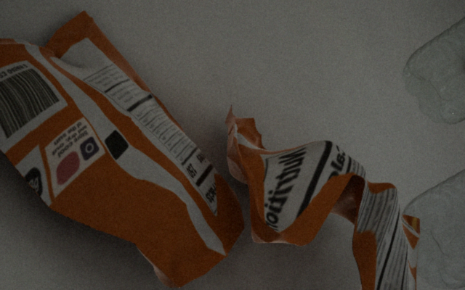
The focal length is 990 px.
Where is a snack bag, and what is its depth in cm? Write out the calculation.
Location: (56, 144)
Opposite edges: (9, 38), (202, 275)
Size in pixels = sqrt((202 - 9)^2 + (275 - 38)^2) = 306 px
Actual size ≈ 13.7 cm
Distance from the camera = focal length * actual size / size in pixels = 990 * 13.7 / 306 = 44.3 cm
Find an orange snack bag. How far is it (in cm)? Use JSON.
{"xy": [278, 177], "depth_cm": 47.6}
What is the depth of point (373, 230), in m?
0.493
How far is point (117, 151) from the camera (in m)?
0.439
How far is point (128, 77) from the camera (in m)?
0.506
